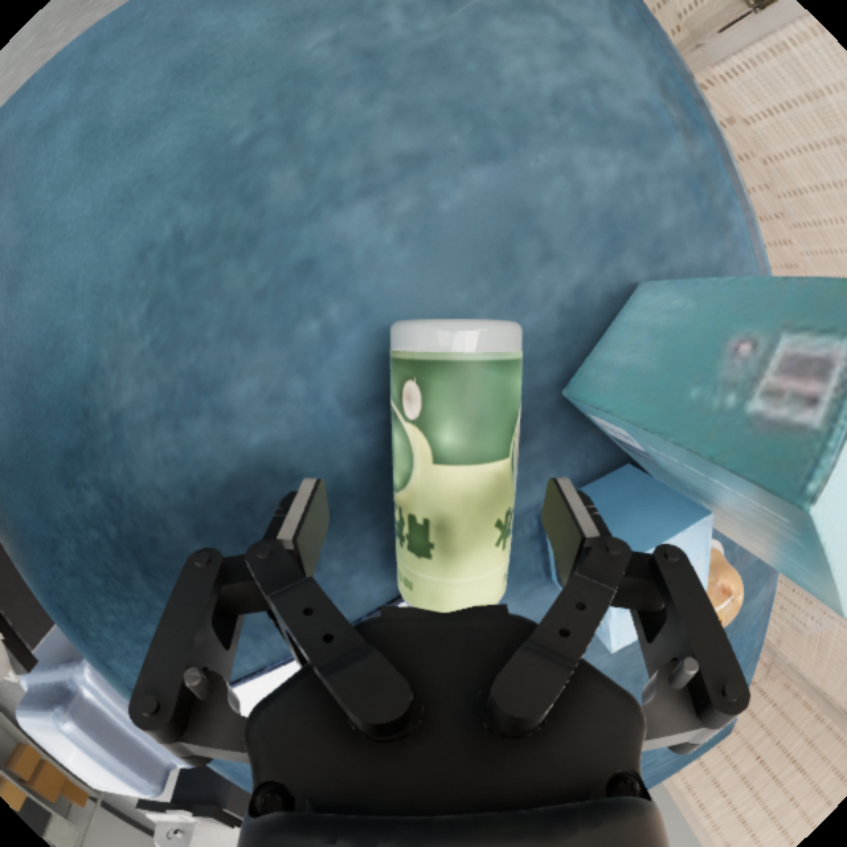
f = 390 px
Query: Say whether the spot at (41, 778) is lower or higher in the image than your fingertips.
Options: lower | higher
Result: lower
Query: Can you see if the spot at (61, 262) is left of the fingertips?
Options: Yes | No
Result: Yes
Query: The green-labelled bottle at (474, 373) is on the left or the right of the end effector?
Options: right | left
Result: right
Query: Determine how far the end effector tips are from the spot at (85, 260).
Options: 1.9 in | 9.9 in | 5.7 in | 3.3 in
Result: 9.9 in
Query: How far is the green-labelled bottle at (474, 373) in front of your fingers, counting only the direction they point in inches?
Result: 0.7 in.
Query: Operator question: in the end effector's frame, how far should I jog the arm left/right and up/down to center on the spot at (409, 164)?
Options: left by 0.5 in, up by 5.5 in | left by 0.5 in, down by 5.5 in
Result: left by 0.5 in, up by 5.5 in
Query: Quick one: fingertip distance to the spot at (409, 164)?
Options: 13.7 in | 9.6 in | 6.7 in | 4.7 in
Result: 6.7 in
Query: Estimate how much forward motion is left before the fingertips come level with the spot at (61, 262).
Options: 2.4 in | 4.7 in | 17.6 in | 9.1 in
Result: 2.4 in
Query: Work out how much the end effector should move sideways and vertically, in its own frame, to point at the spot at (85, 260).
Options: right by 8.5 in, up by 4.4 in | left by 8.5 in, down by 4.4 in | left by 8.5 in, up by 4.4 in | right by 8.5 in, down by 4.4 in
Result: left by 8.5 in, up by 4.4 in
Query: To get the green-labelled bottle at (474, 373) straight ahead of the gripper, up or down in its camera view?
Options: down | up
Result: up
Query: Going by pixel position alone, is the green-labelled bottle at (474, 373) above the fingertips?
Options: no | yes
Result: yes
